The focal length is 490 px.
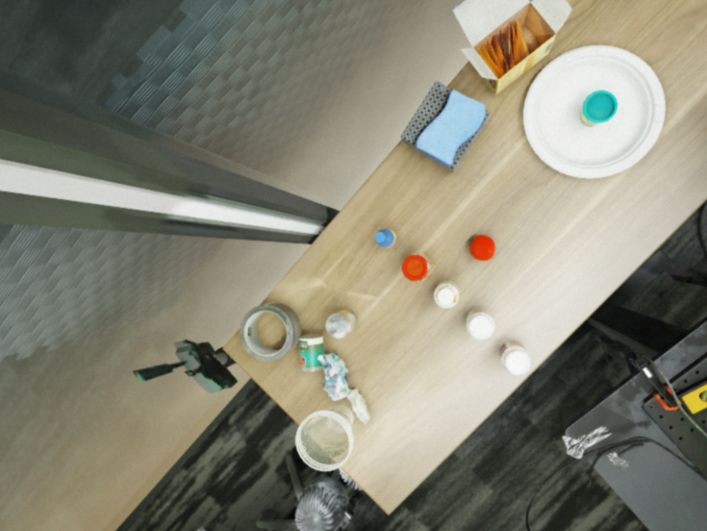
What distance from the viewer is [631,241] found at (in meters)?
0.82

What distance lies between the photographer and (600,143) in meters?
0.82

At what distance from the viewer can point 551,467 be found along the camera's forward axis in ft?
6.13

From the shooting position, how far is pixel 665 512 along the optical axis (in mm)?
926

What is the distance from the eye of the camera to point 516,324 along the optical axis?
0.86m

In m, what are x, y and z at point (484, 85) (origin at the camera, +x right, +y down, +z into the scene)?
(0.231, -0.318, 0.862)

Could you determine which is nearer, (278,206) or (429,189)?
(278,206)

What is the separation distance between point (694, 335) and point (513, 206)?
42.4cm

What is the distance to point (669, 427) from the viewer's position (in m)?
0.91

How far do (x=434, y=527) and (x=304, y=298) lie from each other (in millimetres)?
1488

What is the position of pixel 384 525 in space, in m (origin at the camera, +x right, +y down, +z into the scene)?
(0.127, 1.070, 2.016)

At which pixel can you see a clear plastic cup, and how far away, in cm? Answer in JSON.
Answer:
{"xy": [327, 432], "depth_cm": 90.9}

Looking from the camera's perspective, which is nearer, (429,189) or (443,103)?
(443,103)

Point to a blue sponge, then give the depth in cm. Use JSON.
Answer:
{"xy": [443, 139], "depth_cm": 79.7}

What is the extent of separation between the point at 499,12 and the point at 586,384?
4.940ft

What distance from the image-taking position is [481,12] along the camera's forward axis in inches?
30.05

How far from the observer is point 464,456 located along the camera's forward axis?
193.9 cm

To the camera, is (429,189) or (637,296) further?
(637,296)

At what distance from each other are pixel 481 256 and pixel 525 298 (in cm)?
11.5

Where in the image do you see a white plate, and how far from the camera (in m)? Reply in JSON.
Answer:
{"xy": [636, 95], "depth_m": 0.808}
